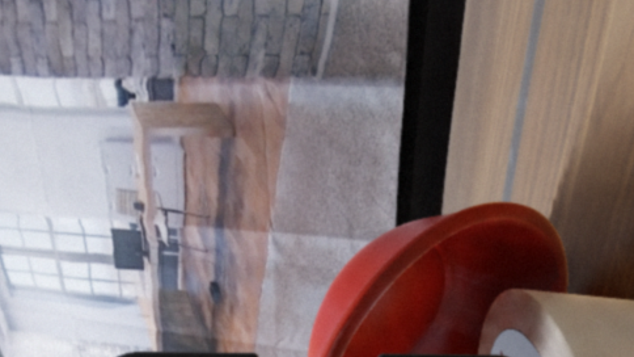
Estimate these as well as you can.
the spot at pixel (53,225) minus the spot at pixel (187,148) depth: 8.6 cm
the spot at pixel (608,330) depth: 11.8 cm
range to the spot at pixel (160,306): 65.6 cm
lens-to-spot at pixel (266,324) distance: 62.5 cm
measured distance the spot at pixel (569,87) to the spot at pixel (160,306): 68.7 cm
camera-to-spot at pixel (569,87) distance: 21.1 cm
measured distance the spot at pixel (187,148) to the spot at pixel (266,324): 32.9 cm
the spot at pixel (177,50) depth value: 53.4 cm
